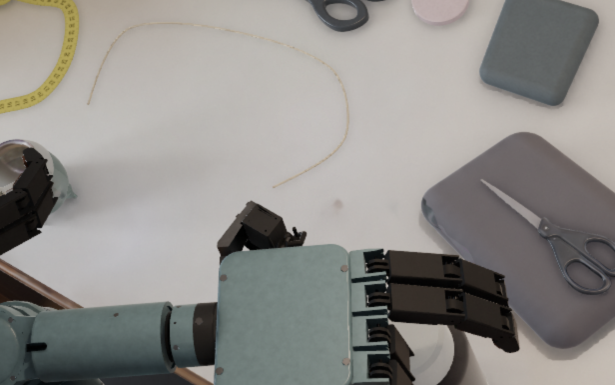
As far as I can tell, the scissors near (574, 241) are 107.6 cm from the camera.
Relative to the camera, the yellow tape measure near (13, 104) sits at a depth of 137.1 cm.
The scene depth at the flat grey-green case near (526, 60) is 120.0 cm.
The picture puts point (356, 320) at a depth of 73.2 cm.
